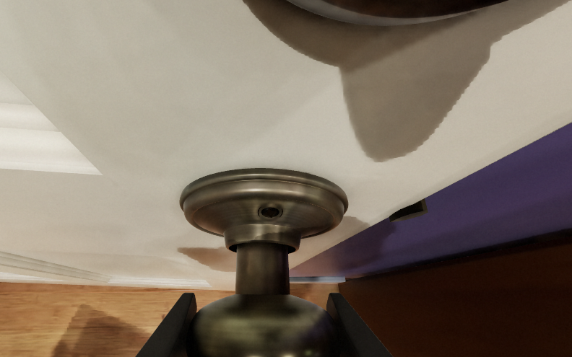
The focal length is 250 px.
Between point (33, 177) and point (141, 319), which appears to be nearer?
point (33, 177)

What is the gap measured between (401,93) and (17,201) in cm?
15.4

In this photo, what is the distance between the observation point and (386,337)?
0.70m

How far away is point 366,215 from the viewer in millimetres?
122

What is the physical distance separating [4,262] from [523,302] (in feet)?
2.48

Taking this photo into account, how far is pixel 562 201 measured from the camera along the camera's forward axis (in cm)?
26.9

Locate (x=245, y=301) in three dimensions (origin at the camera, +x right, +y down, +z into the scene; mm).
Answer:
(-14, 38, 75)

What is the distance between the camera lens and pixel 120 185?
0.280 ft

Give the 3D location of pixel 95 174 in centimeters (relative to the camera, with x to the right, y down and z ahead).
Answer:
(-6.7, -0.2, 7.7)

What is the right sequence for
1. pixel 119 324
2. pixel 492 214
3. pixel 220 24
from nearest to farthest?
pixel 220 24 < pixel 492 214 < pixel 119 324

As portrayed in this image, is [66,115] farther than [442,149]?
No

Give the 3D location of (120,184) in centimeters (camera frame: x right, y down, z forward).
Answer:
(-6.4, 0.2, 8.5)

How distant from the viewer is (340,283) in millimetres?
973

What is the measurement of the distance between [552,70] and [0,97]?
0.14 metres

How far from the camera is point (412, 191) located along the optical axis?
0.10 m

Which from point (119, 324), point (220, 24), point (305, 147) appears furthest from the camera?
point (119, 324)

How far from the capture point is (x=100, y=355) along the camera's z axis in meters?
0.71

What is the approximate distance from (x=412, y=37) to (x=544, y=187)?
10.46 inches

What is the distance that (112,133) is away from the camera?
0.06m

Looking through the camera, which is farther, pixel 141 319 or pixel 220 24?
pixel 141 319

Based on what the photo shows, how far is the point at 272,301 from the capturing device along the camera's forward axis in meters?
0.07

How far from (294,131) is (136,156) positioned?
4.8 cm

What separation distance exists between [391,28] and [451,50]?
0.01 m
